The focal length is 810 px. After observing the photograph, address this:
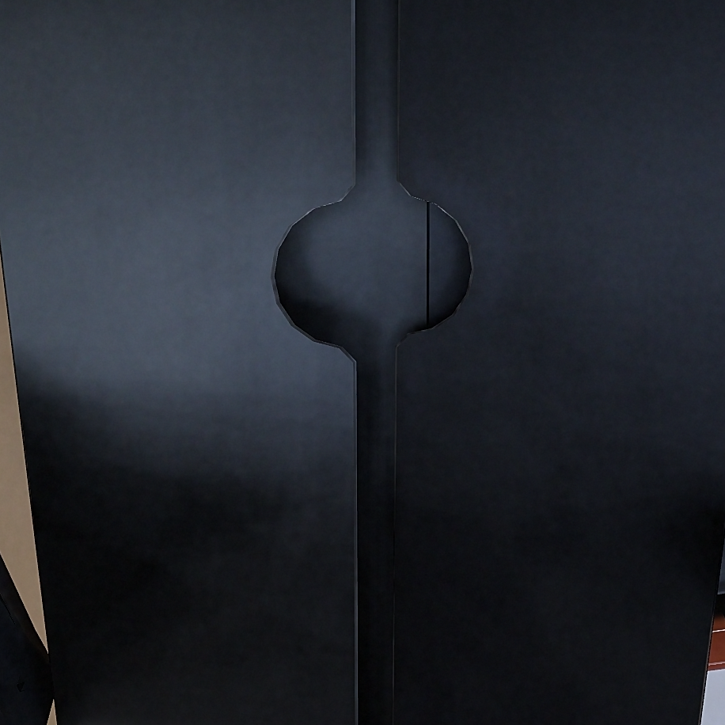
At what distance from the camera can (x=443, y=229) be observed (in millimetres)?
115

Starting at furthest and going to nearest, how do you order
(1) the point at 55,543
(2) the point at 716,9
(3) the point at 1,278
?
(3) the point at 1,278, (1) the point at 55,543, (2) the point at 716,9

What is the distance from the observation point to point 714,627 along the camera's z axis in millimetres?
308

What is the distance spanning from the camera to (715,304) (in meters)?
0.101

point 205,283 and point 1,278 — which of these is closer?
point 205,283

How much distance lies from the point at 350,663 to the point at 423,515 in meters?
0.025

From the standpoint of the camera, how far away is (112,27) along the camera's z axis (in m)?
0.096

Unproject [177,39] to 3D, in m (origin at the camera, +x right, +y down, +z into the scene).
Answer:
(-0.022, -0.039, 0.096)

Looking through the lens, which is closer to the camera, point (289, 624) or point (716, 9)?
point (716, 9)

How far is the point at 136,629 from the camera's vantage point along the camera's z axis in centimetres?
11.8

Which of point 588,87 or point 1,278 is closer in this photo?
point 588,87

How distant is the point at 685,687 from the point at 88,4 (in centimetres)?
12.0

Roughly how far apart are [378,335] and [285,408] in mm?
19

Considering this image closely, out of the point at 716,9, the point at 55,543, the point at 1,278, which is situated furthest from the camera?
the point at 1,278

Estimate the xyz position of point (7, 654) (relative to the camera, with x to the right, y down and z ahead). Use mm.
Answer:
(-51, 42, 115)

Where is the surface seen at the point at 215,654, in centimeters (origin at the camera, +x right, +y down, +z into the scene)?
(-2.2, 4.3, 12.0)

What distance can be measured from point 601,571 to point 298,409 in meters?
0.049

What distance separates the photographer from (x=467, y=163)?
0.106 m

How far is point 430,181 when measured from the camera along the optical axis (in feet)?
0.353

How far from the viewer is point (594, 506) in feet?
0.370

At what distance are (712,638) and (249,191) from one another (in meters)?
0.284

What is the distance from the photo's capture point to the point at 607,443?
11.0 centimetres
